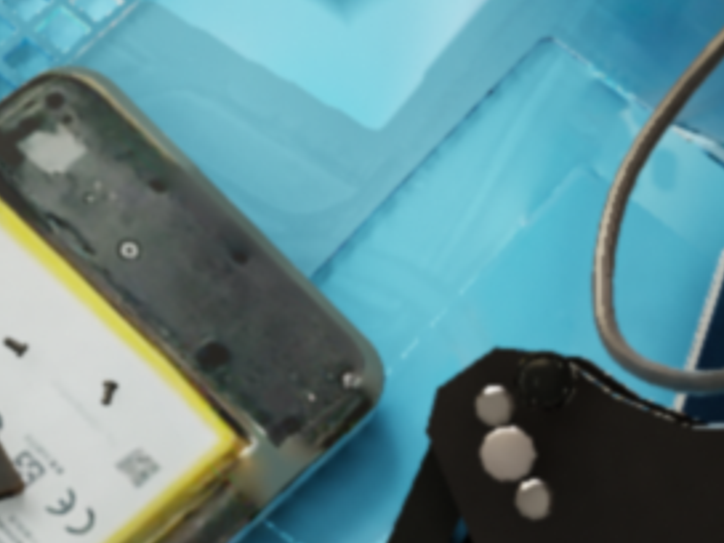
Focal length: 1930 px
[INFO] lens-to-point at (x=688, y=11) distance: 35.3 cm
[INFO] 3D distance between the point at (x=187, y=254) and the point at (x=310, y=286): 2.0 cm
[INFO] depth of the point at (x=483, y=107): 33.6 cm
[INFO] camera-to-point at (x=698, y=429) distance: 19.1 cm
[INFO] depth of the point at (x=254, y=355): 29.4 cm
